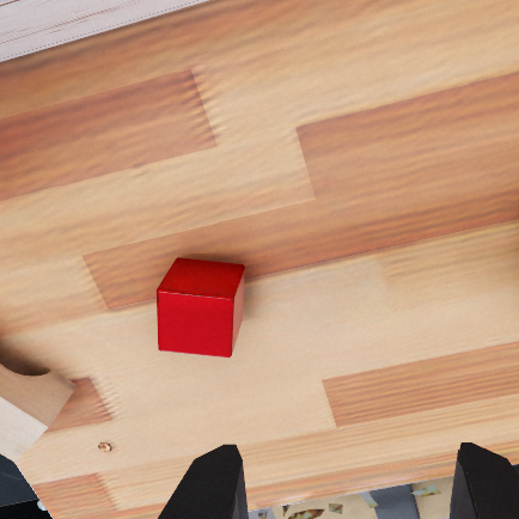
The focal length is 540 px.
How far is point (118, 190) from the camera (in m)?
0.219
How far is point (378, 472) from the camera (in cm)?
28.7
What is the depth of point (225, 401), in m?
0.266
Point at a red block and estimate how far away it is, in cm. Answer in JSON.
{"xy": [191, 293], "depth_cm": 20.6}
